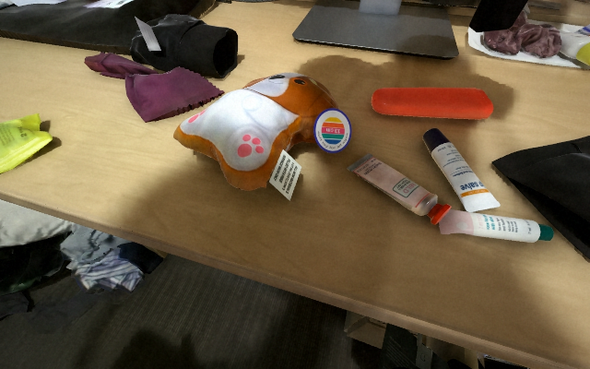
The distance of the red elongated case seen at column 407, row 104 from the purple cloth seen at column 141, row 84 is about 0.29 m.
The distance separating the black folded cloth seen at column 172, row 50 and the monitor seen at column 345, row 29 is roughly 0.27 m.
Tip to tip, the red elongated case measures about 0.12 m.
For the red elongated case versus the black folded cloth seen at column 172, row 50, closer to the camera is the red elongated case.
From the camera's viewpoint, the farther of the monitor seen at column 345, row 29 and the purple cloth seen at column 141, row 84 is the monitor.
